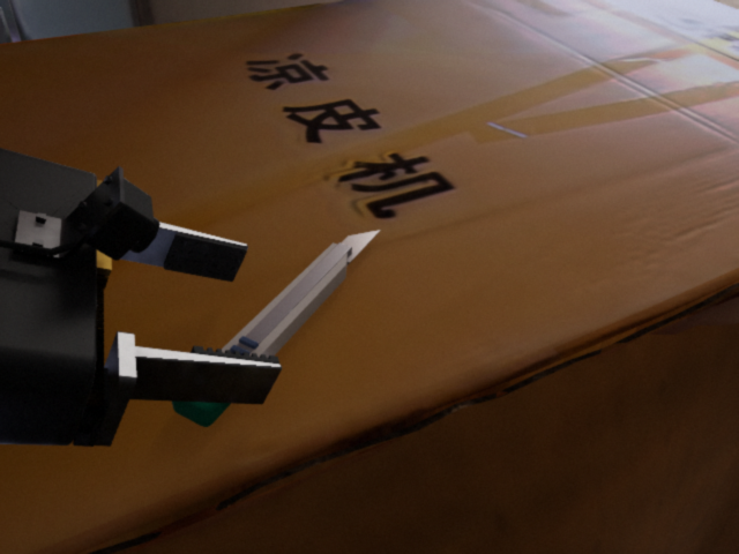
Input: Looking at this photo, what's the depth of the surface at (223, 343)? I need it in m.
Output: 0.335 metres
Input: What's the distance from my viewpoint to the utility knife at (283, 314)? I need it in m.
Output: 0.337 metres
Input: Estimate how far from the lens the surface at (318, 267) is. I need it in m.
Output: 0.367 metres
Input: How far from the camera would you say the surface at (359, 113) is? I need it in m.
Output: 0.540 metres
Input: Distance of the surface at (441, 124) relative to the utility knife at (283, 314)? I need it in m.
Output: 0.263 metres
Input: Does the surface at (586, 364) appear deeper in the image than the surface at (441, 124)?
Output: no
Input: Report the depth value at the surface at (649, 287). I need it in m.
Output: 0.381 metres
